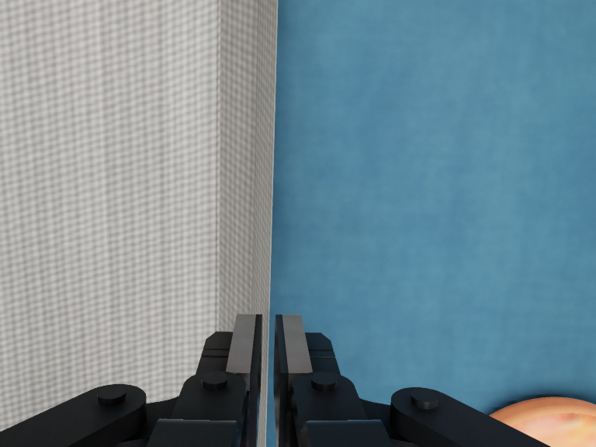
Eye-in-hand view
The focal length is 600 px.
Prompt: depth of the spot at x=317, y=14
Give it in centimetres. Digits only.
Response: 19.2

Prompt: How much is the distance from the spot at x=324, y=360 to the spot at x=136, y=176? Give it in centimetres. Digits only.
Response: 9.6

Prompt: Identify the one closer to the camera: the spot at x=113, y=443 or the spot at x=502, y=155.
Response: spot at x=113, y=443

